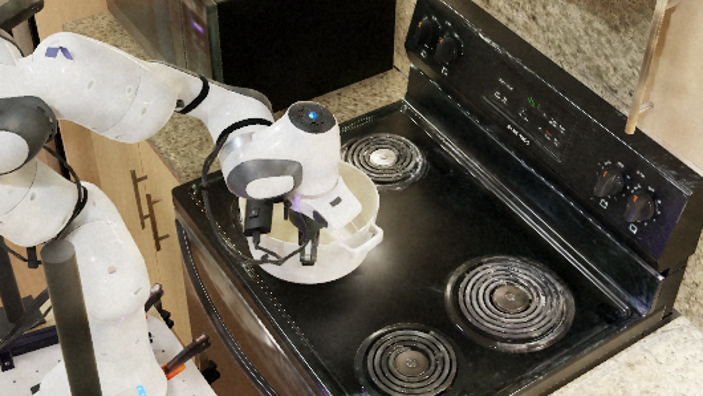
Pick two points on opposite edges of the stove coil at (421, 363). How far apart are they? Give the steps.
True size ~ 14.8 cm
Opposite edges: (367, 363), (455, 363)
Size in pixels = 455 - 367 = 88 px
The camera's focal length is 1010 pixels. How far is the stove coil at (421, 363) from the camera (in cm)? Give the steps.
Depth = focal length * true size / size in pixels = 1010 * 14.8 / 88 = 169.9 cm
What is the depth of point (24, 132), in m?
1.181
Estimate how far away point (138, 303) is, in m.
1.428
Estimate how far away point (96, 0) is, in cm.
256.3
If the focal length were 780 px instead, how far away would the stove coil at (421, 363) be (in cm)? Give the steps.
Depth = focal length * true size / size in pixels = 780 * 14.8 / 88 = 131.2 cm
